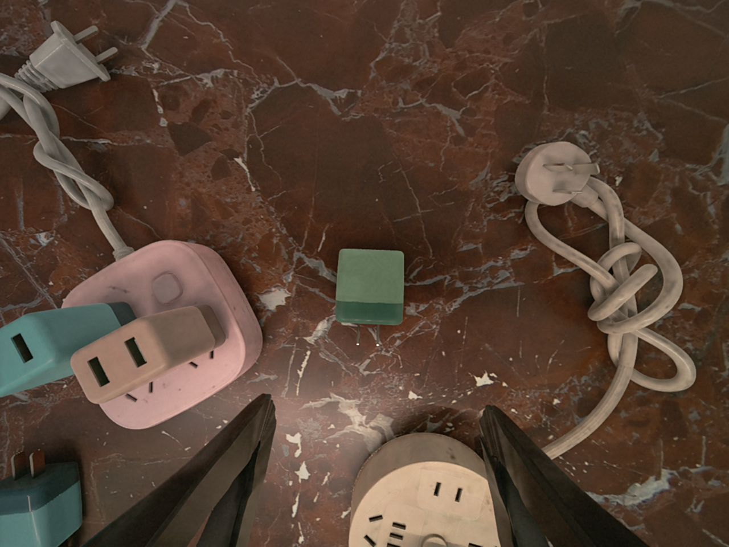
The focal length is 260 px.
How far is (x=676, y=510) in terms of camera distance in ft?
0.58

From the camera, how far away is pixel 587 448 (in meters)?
0.18

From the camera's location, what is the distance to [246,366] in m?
0.16

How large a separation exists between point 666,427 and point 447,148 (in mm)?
243

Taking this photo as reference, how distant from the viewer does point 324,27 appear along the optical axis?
184 mm

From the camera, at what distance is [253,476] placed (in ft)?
0.27

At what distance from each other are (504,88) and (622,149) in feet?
0.30

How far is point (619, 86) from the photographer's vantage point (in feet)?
0.59

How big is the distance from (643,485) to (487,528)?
0.403 feet

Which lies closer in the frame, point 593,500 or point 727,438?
point 593,500

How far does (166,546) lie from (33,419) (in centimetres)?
25.2

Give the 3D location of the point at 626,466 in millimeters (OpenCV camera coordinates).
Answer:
(180, 132, 179)

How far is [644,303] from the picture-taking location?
0.18m

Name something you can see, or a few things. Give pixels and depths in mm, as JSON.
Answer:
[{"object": "beige round power strip cord", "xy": [622, 380], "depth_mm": 162}, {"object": "green plug", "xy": [368, 285], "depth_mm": 155}, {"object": "knotted white cord", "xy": [65, 49], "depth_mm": 162}]

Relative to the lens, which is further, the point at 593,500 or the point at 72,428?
the point at 72,428

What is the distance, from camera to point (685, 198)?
0.18 meters

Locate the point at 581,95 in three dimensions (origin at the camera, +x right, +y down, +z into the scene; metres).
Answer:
(0.150, -0.123, 0.180)
